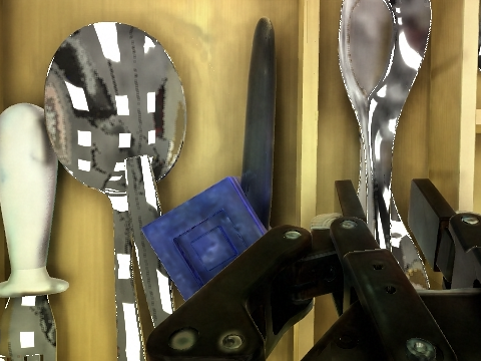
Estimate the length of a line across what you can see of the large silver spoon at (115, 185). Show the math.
Actual span ~ 12.9 cm
Endpoints: (115, 22), (115, 312)
Span in the image = 312 - 22 = 290 px
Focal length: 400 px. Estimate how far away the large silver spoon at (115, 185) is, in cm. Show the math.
Distance = focal length * actual span / span in the image = 400 * 12.9 / 290 = 17.8 cm
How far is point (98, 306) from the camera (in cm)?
19.2
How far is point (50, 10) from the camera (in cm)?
18.7
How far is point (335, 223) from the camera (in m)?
0.12
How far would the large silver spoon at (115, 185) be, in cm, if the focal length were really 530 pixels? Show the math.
Distance = focal length * actual span / span in the image = 530 * 12.9 / 290 = 23.6 cm
